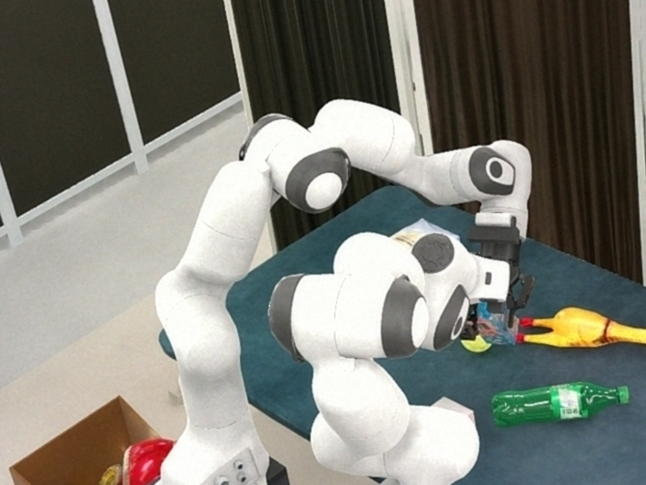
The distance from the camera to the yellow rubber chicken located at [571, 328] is 3.08 m.
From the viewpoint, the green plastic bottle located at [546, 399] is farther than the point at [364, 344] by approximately 0.76 m.
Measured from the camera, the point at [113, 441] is 3.82 m away.
